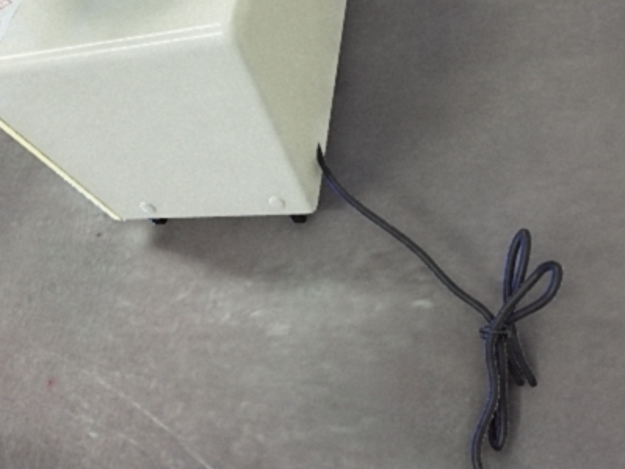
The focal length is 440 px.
Let me know the depth of the black power cord at column 505, row 328.
~30.3cm
Depth estimate for the spot at column 18, row 184, please.
~55.3cm
camera to the spot at column 121, row 450 distance pls
~35.4cm
